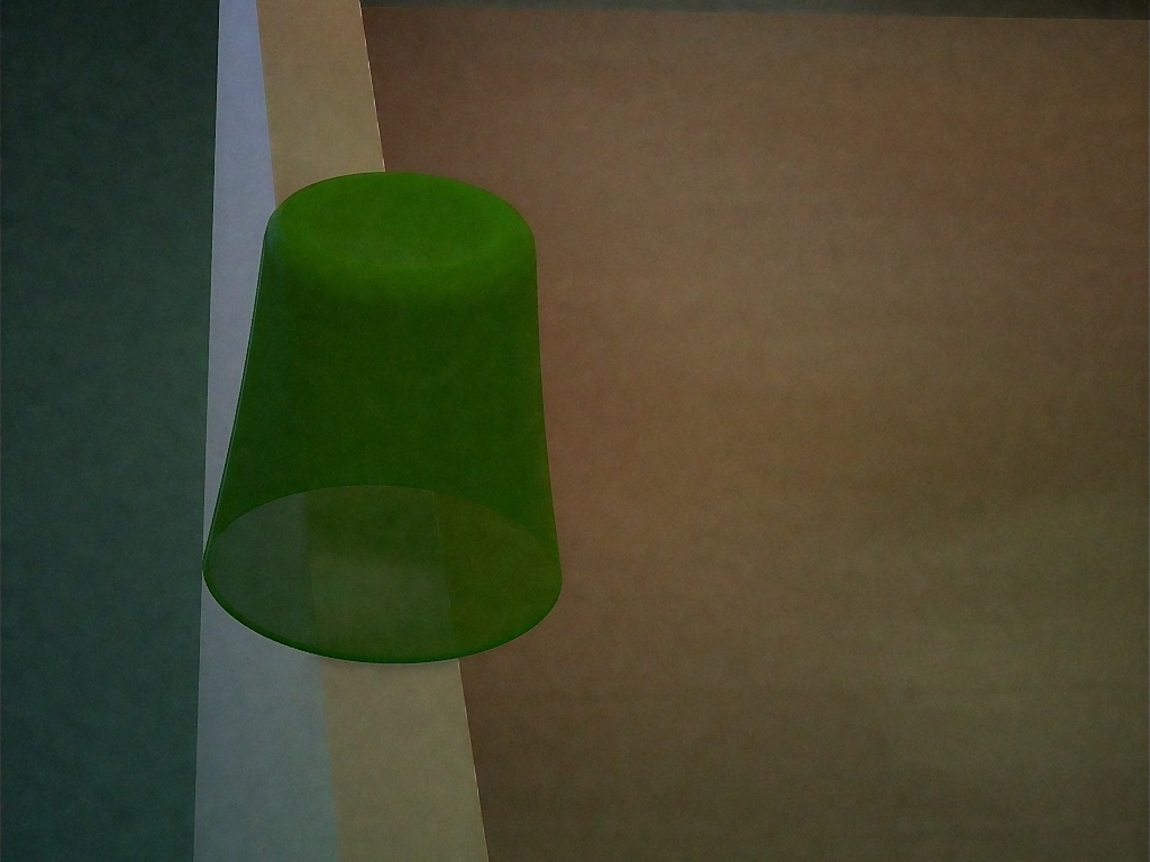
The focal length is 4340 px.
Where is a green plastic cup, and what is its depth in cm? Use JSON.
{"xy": [435, 434], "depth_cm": 87.9}
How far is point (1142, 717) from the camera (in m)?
1.014
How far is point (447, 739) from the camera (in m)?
0.872
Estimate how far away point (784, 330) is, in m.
1.182
